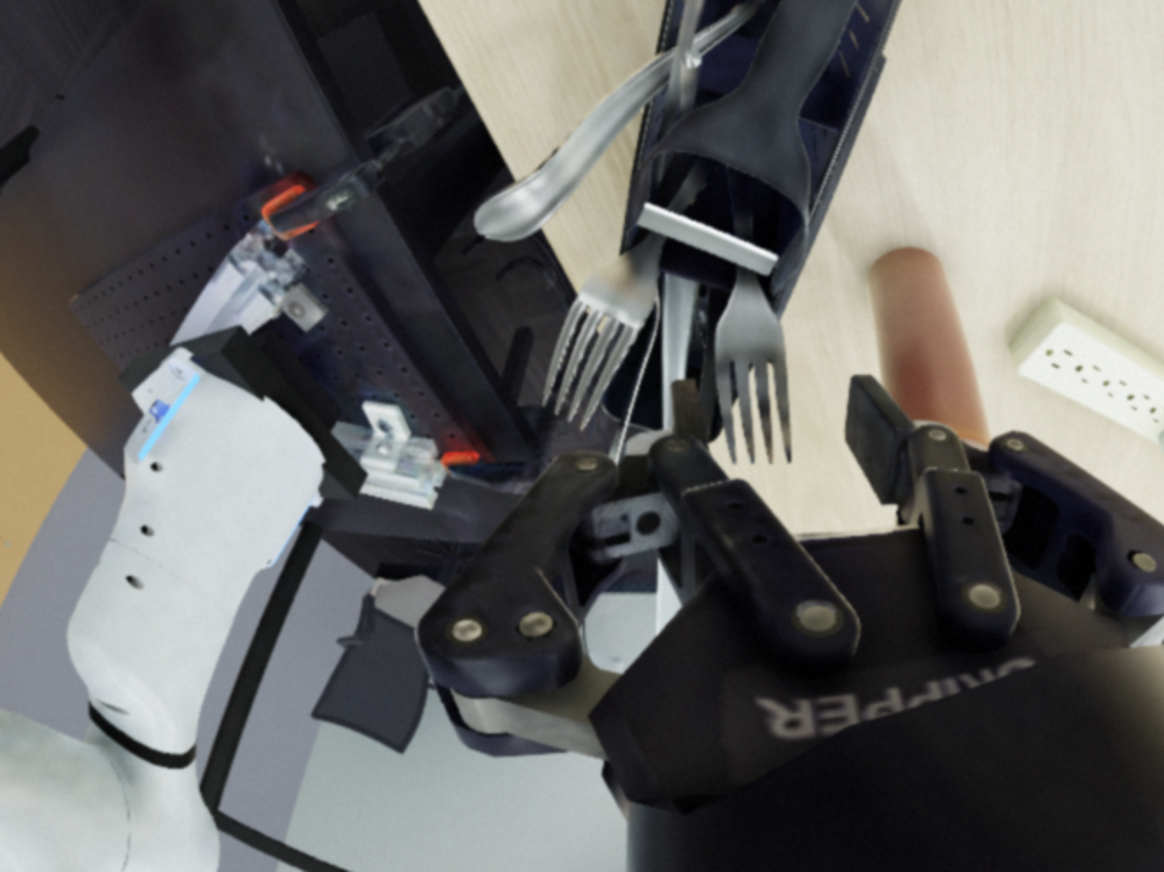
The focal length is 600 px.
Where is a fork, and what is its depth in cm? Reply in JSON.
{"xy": [760, 335], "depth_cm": 20.8}
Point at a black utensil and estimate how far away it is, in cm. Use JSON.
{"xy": [792, 37], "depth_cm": 12.9}
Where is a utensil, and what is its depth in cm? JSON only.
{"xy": [515, 200], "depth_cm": 15.1}
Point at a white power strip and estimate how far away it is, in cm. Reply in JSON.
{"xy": [1084, 351], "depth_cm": 29.7}
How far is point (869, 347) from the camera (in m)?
0.364
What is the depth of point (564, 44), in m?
0.248
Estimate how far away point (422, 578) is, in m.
1.893
